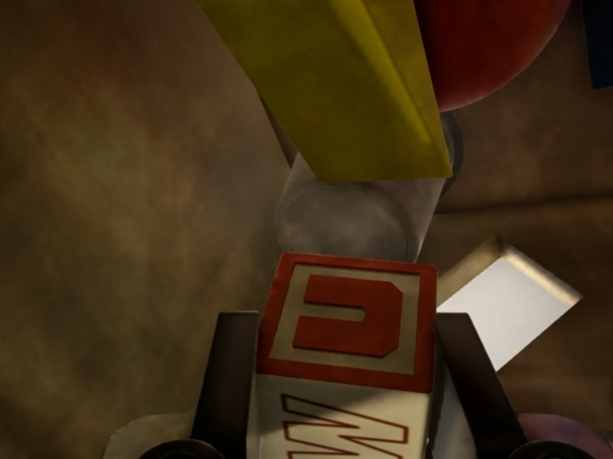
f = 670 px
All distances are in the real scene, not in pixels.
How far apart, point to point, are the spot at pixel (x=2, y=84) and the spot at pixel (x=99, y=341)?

0.051 meters

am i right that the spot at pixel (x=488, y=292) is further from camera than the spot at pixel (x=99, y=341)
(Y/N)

Y

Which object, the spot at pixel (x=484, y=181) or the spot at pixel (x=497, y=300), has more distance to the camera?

the spot at pixel (x=497, y=300)

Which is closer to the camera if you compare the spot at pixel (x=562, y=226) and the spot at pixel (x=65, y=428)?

the spot at pixel (x=65, y=428)

